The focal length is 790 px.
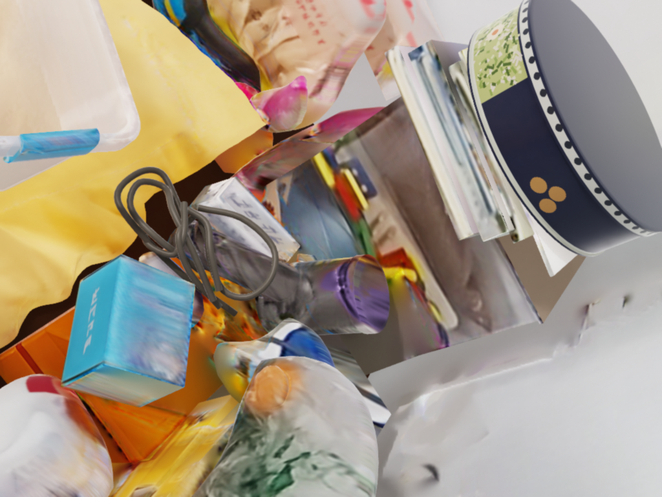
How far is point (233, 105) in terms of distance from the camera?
2.895 feet

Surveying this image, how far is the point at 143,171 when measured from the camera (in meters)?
0.751

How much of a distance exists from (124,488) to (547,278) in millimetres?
467

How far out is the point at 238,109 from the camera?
882 millimetres

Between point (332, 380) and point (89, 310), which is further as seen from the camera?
point (332, 380)

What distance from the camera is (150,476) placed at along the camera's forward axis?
62.3cm

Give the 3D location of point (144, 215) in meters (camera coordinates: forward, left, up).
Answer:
(0.823, 0.194, 0.035)

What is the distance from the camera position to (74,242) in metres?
0.775

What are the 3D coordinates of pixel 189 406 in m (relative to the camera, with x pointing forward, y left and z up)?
(0.701, 0.125, -0.140)

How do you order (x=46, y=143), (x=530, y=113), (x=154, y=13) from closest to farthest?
(x=46, y=143) < (x=530, y=113) < (x=154, y=13)

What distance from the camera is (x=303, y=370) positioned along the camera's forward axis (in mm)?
681

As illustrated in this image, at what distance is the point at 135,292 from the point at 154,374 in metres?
0.067

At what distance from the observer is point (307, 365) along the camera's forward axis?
68.7 cm

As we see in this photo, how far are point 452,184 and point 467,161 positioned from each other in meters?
0.025

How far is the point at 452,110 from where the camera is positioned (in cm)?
73.2

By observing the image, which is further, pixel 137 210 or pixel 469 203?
pixel 137 210

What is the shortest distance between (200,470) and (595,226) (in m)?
0.403
